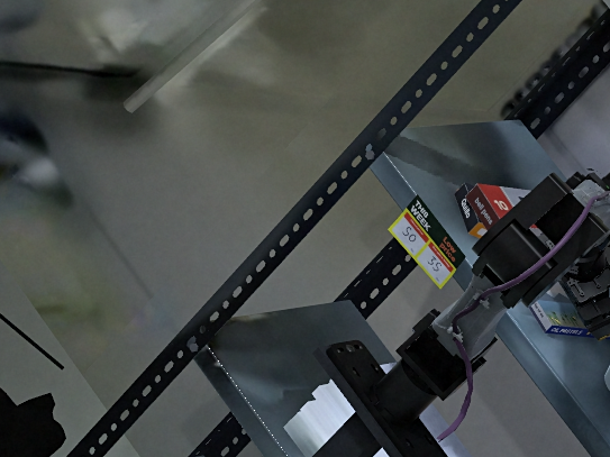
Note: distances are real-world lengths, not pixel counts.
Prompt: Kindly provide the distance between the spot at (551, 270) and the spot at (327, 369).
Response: about 1.3 ft

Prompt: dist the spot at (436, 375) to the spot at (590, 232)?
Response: about 1.1 ft

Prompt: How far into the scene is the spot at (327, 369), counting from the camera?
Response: about 12.4 ft

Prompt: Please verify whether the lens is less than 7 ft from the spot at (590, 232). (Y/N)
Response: N

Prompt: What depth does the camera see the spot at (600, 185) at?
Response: about 12.2 ft

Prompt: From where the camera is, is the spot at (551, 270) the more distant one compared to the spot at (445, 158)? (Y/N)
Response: N

